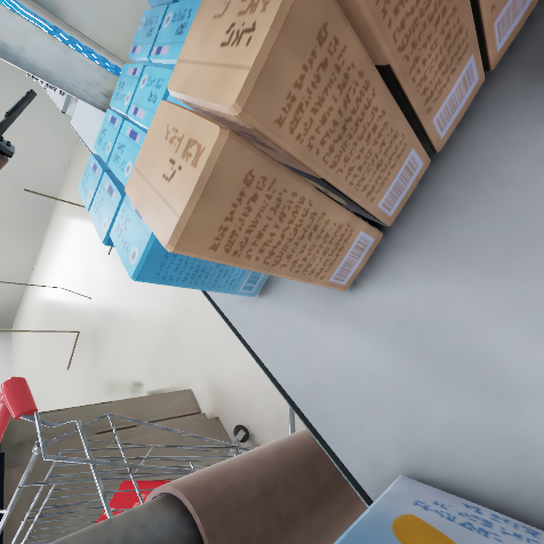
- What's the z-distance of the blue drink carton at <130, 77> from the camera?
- 8.0 inches
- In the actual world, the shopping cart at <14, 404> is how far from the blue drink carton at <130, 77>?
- 23.1 inches
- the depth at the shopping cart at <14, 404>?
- 20.3 inches
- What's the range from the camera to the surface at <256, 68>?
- 2.7 inches
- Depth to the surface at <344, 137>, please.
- 3.8 inches
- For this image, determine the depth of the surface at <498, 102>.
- 4.9 inches
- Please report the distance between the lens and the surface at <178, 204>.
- 3.2 inches
